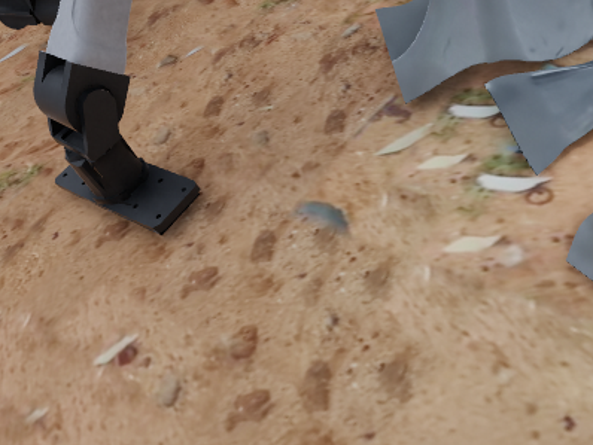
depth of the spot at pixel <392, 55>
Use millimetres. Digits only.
738
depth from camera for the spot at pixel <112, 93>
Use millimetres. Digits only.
666
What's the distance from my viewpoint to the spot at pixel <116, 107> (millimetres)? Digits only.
675
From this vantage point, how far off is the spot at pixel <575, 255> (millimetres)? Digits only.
491
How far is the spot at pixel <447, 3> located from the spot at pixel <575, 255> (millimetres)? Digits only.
308
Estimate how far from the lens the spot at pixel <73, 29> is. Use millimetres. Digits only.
634
